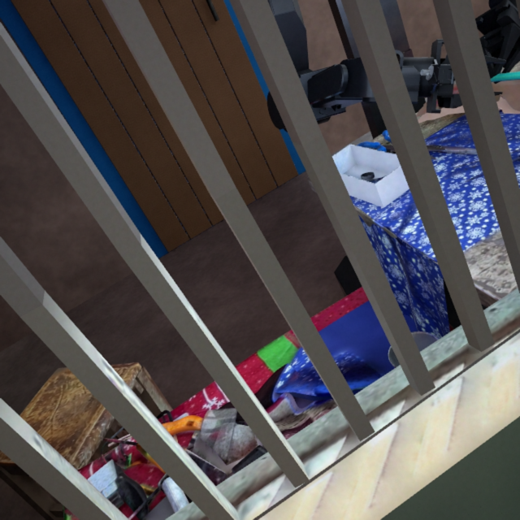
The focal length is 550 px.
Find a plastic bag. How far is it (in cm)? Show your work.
Pixel: (226, 434)
Edges: (209, 446), (239, 424)
Size in pixels = √((239 − 209)² + (446 − 424)²) = 37 px
Physical size ≈ 6.2 cm
Distance from the camera = focal length × physical size ÷ size in pixels = 550 × 6.2 ÷ 37 = 92.2 cm
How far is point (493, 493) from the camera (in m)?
0.55
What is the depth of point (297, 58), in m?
1.13
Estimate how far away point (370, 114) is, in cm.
142.1
